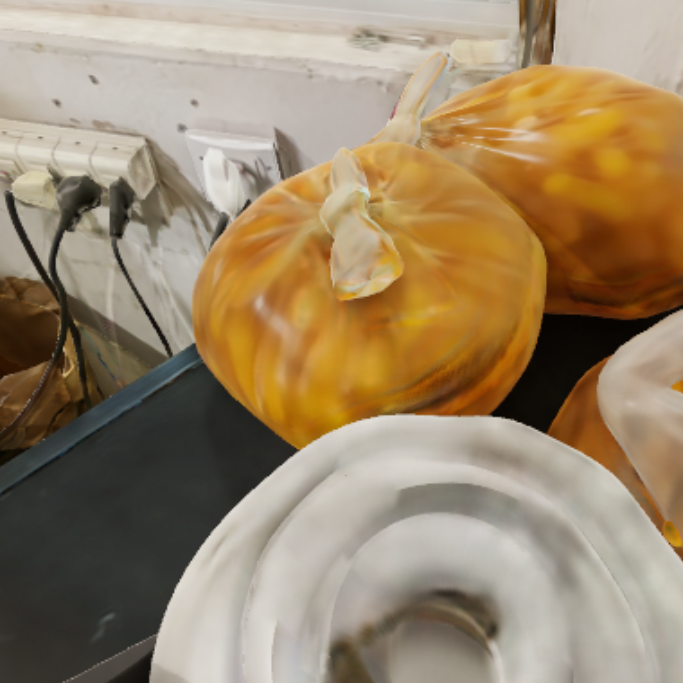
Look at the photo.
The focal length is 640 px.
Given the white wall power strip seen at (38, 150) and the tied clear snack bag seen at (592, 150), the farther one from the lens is the white wall power strip.
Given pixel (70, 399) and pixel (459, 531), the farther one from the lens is pixel (70, 399).
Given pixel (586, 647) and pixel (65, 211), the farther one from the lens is pixel (65, 211).
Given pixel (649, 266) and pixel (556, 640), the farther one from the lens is pixel (649, 266).
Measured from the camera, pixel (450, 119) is 30.7 centimeters away.
